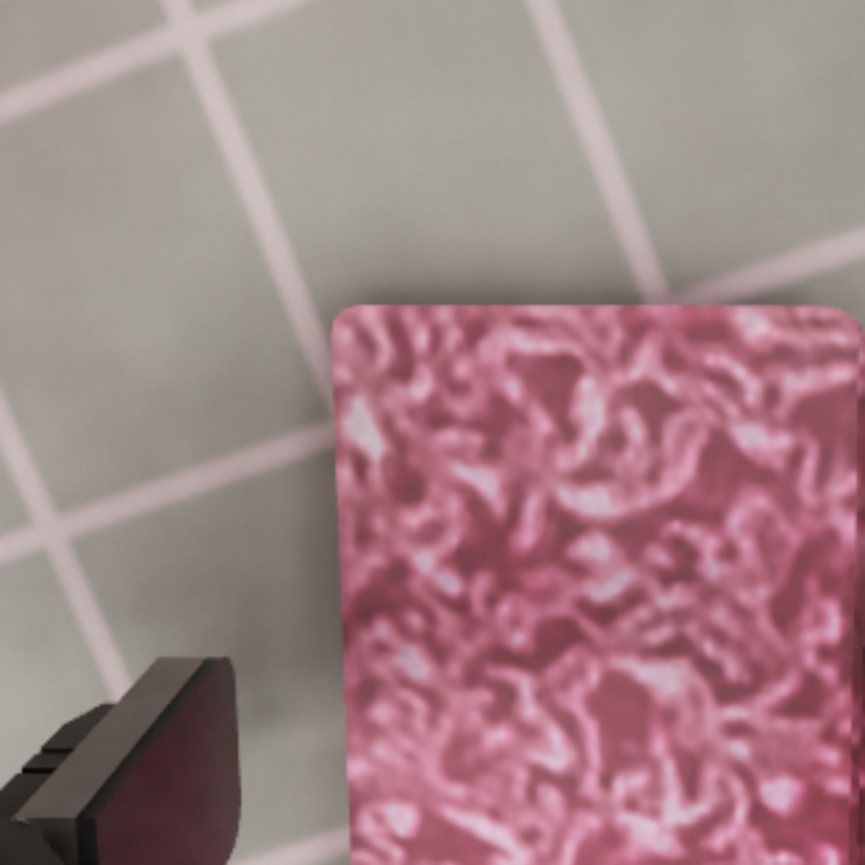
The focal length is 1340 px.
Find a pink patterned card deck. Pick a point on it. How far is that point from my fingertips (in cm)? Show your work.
Where the fingertips would meet: pixel (633, 717), depth ≈ 15.0 cm
Pink patterned card deck: pixel (522, 650), depth ≈ 14.9 cm
Ahead = object depth - fingertip depth = 14.9 - 15.0 = -0.1 cm
Right of the fingertips ≈ -1.2 cm
Down from the fingertips ≈ -0.8 cm
Total distance = √(ahead² + right² + down²) = √((-0.1)² + (-1.2)² + (-0.8)²) = 1.4 cm
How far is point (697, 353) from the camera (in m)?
0.14
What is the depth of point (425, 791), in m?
0.15
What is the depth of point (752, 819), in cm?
15.0
